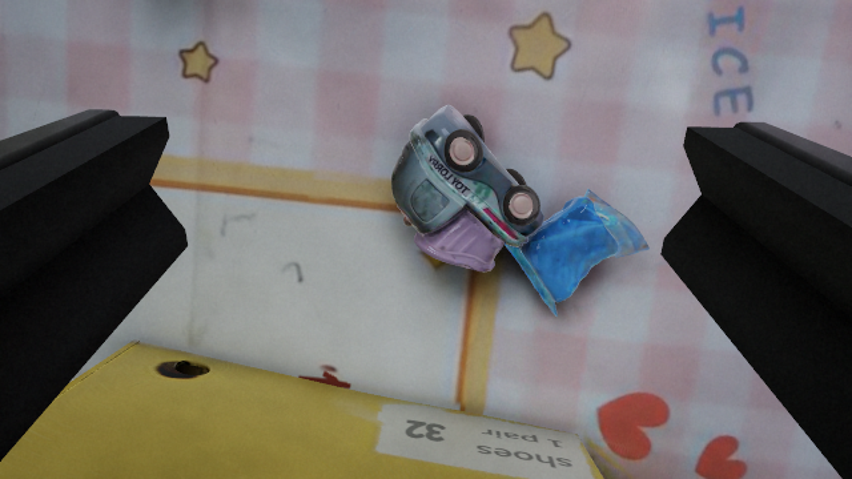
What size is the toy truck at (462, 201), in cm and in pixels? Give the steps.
True span ≈ 5.4 cm
Edge pixels: (410, 135), (500, 249)
Apparent span = √((500 − 410)² + (249 − 135)²) = 145 px
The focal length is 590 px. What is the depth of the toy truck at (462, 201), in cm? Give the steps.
Distance from the camera = focal length × true span ÷ apparent span = 590 × 5.4 ÷ 145 = 22.0 cm
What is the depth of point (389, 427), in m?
0.243
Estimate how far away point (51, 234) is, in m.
0.065
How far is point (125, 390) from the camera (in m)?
0.221
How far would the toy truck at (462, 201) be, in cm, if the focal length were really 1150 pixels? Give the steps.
Distance from the camera = focal length × true span ÷ apparent span = 1150 × 5.4 ÷ 145 = 42.8 cm
